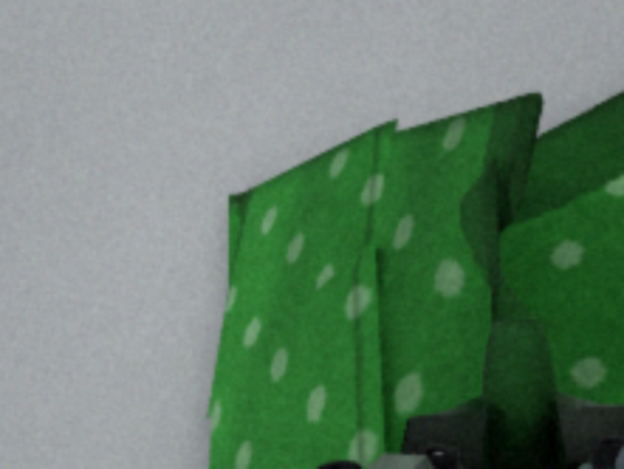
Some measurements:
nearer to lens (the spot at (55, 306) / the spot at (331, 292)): the spot at (331, 292)
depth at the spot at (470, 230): 262 mm
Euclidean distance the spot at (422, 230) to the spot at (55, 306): 158 mm
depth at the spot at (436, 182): 287 mm
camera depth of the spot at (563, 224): 341 mm
